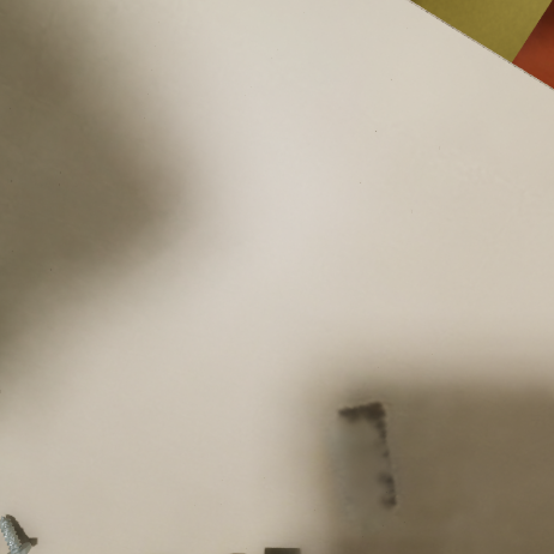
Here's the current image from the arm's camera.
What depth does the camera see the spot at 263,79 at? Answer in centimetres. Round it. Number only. 8
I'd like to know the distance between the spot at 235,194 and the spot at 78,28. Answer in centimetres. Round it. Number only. 4
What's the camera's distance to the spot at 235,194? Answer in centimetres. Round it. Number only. 8
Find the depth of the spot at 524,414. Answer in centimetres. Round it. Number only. 9
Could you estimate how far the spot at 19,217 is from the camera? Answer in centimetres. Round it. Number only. 8
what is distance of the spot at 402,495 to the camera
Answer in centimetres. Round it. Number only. 9
